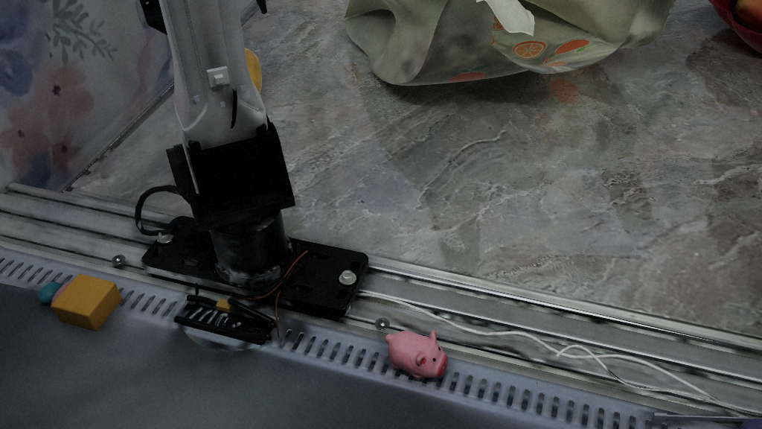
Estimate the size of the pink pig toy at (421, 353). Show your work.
Real size ≈ 4.3 cm
Endpoints: (389, 356), (444, 352)
Size in pixels = √((444 − 389)² + (356 − 352)²) = 55 px
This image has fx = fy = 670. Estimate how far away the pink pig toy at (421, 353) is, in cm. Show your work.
Distance = focal length × real size / size in pixels = 670 × 4.3 / 55 = 52.4 cm
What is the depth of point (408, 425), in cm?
49.4
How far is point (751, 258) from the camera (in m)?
0.609
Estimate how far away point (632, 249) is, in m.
0.623
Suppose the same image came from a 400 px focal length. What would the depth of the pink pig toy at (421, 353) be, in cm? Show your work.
Distance = focal length × real size / size in pixels = 400 × 4.3 / 55 = 31.3 cm
